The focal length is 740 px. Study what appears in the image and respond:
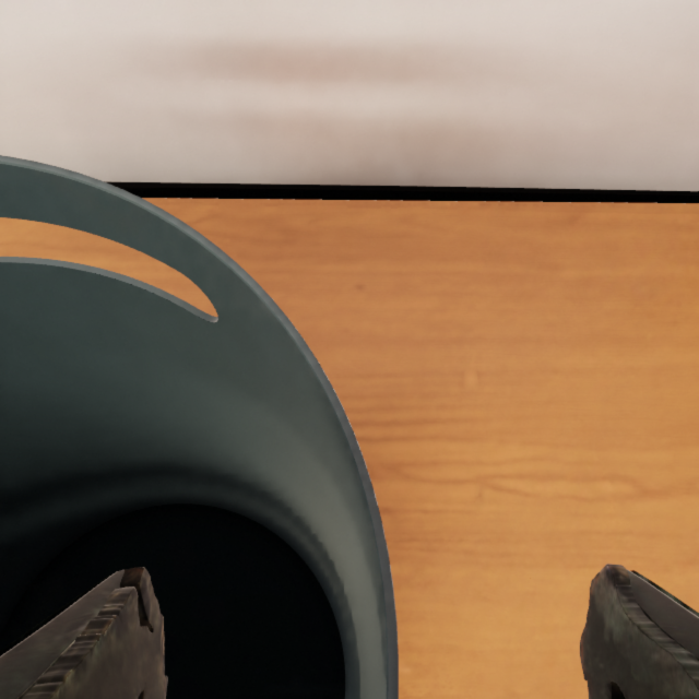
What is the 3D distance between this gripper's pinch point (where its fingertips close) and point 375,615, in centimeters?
5.5

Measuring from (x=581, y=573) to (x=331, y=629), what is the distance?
5.55 inches

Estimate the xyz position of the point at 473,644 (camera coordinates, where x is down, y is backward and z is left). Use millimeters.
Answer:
(158, -395, -66)

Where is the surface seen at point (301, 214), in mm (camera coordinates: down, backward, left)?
(-94, -516, 33)

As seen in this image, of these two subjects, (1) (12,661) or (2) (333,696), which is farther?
(2) (333,696)

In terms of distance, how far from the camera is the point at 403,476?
0.435 meters

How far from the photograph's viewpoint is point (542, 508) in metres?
0.425

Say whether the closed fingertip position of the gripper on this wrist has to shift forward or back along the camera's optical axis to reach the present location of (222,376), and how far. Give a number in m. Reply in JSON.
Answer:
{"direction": "forward", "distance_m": 0.135}

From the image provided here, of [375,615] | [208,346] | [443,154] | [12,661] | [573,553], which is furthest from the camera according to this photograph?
[443,154]

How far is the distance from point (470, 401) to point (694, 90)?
9.12 inches

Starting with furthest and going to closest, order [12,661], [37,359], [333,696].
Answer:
[333,696], [37,359], [12,661]

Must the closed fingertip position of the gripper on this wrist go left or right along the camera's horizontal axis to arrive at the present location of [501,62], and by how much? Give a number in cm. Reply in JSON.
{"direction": "right", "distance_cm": 8.7}

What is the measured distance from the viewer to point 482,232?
50.6cm

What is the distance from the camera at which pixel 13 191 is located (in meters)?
0.184

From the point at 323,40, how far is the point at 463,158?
0.137 metres

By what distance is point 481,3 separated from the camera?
398 mm

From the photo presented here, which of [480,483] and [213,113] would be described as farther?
[213,113]

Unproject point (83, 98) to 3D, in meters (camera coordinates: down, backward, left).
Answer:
(-0.161, -0.476, 0.171)

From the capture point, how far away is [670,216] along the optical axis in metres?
0.507

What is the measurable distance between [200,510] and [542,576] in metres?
0.195

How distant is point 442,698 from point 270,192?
357 mm

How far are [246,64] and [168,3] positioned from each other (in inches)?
2.22

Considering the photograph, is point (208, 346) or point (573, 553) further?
point (573, 553)

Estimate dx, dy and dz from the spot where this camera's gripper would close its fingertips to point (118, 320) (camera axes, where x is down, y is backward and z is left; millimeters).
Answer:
(-46, -135, 76)

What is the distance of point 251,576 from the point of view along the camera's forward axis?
405 millimetres

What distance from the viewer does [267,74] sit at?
45.1cm

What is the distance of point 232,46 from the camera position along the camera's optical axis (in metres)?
0.432
